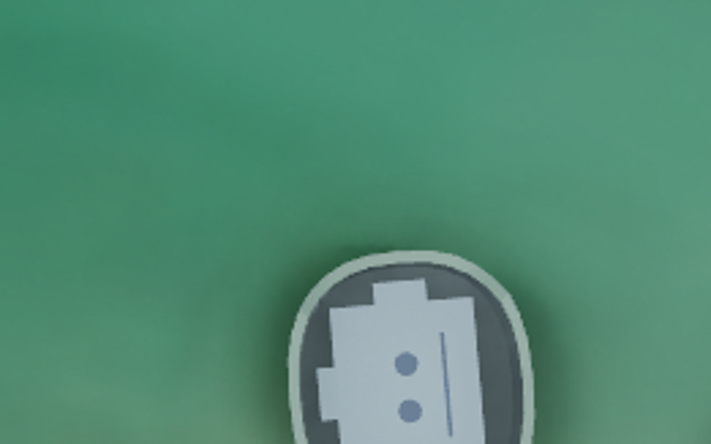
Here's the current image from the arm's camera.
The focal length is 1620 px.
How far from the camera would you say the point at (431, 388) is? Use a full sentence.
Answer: Measured from the camera, the point at (431, 388) is 17.3 cm away.
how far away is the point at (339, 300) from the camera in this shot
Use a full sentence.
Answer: Along the camera's viewing axis, the point at (339, 300) is 17.5 cm out.
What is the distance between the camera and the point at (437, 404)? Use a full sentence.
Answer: The camera is separated from the point at (437, 404) by 17.3 cm.
